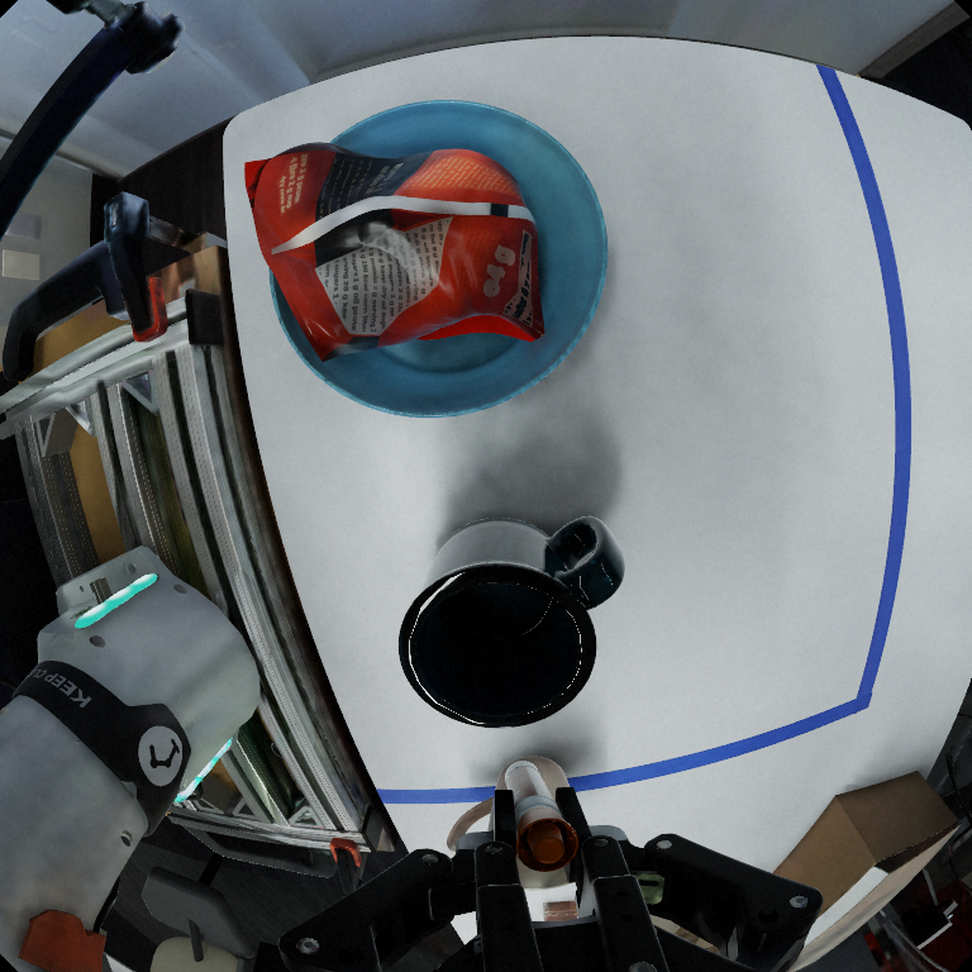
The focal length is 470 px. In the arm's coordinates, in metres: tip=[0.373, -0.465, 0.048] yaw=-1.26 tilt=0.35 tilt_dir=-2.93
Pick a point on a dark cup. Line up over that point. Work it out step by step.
Dark cup: at (515, 668)
Spot straight below the gripper: (532, 781)
Gap right in the image ≈ -0.005 m
Gap up in the image ≈ -0.021 m, after correcting for the viewing angle (in raw pixels, the point is above the landing spot)
Image right, in the arm's axes = (cos(yaw), sin(yaw)) = (cos(-1.26), sin(-1.26)) = (0.306, -0.952)
Image up, in the arm's axes = (-sin(yaw), cos(yaw)) = (0.952, 0.306)
Move = gap right × image right + gap up × image up = -0.005 × (0.306, -0.952) + (-0.021) × (0.952, 0.306) = (-0.022, -0.002) m
New position = tip + move = (0.373, -0.465) + (-0.022, -0.002) = (0.351, -0.467) m
Length of the move = √((-0.022)² + (-0.002)²) = 0.022 m
Lined up before the move (within 0.02 m)? 0.022 ≥ 0.02, so no
